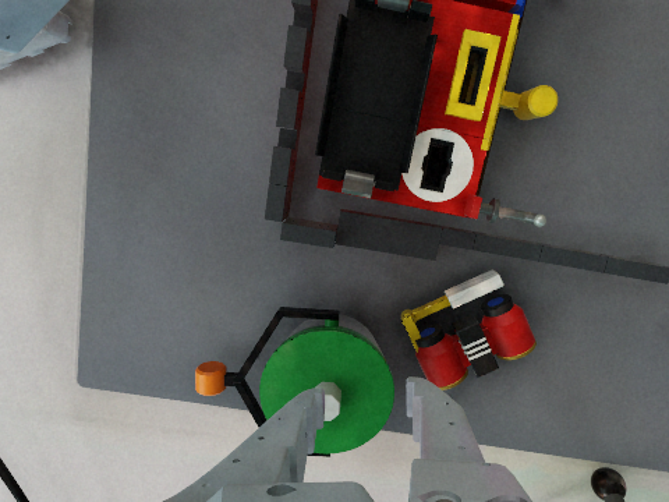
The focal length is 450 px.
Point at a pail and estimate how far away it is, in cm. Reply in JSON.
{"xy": [216, 371], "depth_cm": 19.4}
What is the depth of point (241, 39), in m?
0.199
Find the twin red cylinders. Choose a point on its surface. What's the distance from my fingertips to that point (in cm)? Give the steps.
Where the fingertips would meet: at (376, 397), depth ≈ 14.5 cm
Twin red cylinders: at (438, 357), depth ≈ 20.6 cm
Ahead = object depth - fingertip depth = 20.6 - 14.5 = 6.1 cm
Right of the fingertips ≈ 3.0 cm
Down from the fingertips ≈ 0.2 cm
Straight-line distance = sqrt(ahead^2 + right^2 + down^2) = sqrt(6.1^2 + 3.0^2 + 0.2^2) = 6.8 cm
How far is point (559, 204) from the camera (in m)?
0.215
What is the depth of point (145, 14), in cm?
19.6
